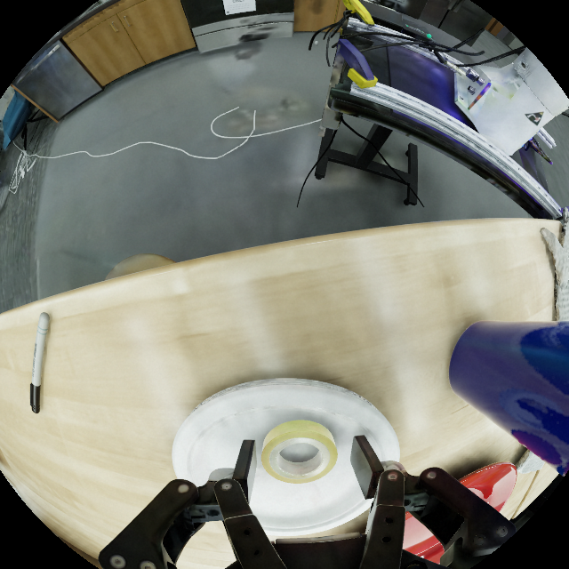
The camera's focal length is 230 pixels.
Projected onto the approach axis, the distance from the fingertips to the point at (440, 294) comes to 1.5 cm.
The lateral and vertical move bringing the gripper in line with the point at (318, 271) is 0.9 cm to the right and 10.9 cm up.
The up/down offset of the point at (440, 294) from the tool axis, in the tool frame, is 9.4 cm up.
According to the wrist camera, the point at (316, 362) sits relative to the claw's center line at 5.4 cm up.
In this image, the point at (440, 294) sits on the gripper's right.
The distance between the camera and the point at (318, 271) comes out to 13.9 cm.
